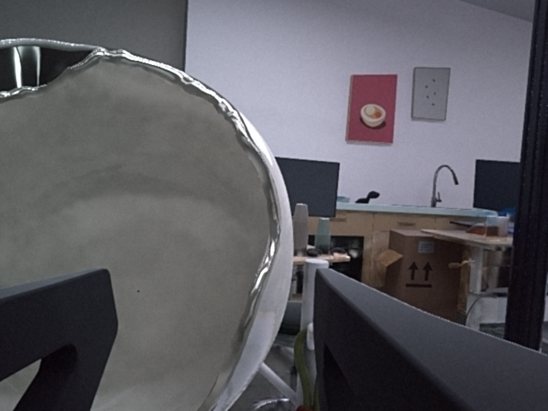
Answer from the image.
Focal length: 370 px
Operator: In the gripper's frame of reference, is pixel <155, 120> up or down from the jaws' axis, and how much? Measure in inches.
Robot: It's 0.9 in up in the gripper's frame.
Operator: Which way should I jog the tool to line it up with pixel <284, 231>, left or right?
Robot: Right, no doubt.
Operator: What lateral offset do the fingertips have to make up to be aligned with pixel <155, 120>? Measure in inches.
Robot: Probably 1.6 in left.
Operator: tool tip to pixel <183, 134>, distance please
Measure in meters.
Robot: 0.107 m from the fingertips.
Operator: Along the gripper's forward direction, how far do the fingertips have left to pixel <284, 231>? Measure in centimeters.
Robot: Something like 3.6 cm.
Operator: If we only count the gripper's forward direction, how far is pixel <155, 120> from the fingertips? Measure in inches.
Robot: I'd say 4.0 in.
